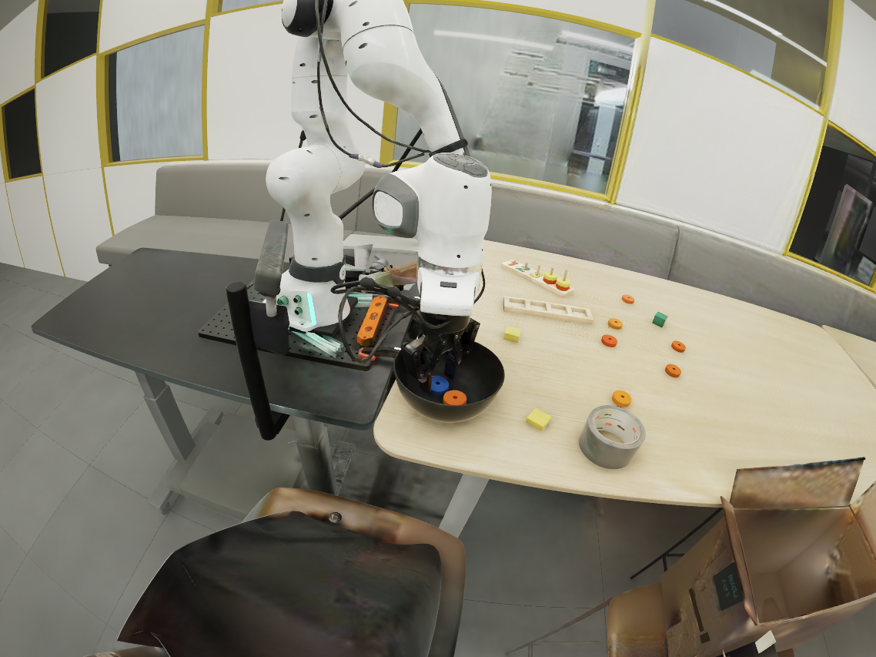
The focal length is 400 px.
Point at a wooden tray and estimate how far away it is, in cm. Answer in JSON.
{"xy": [582, 312], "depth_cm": 93.8}
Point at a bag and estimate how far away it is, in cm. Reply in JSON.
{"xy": [347, 630], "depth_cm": 35.4}
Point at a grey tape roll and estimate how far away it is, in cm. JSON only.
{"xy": [620, 457], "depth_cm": 52.7}
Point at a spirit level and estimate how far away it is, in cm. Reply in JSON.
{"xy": [377, 306], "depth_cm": 98.5}
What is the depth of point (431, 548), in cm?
63.5
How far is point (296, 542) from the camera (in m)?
0.530
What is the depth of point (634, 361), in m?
0.794
